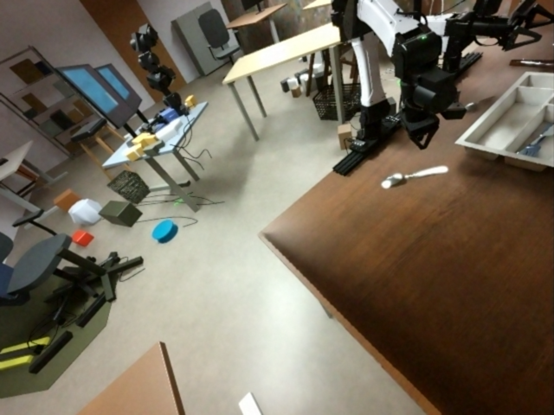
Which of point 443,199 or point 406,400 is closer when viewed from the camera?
point 443,199

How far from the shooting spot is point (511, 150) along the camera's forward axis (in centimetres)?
65.4

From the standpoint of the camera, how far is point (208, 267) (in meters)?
1.765

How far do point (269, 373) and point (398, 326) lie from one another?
0.945 meters

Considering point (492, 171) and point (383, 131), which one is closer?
point (492, 171)

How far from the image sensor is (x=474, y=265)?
20.70 inches

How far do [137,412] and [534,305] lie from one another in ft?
3.021

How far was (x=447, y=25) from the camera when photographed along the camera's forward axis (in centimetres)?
86.8

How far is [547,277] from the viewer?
18.45 inches

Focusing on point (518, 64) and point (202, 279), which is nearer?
point (518, 64)

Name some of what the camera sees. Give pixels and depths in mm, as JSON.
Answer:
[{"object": "silver spoon", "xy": [388, 180], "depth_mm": 752}, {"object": "white compartment container", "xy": [522, 117], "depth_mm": 744}]

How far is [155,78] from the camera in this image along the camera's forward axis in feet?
5.744

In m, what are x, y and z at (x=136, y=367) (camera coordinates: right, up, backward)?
(-0.401, -0.455, -0.655)

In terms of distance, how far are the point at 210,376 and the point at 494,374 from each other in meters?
1.299

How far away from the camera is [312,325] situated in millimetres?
1250

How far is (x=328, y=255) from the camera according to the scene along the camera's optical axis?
26.27 inches

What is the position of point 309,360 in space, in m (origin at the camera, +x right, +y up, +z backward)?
(0.163, -0.767, -1.154)

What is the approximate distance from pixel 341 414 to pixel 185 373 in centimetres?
86.9
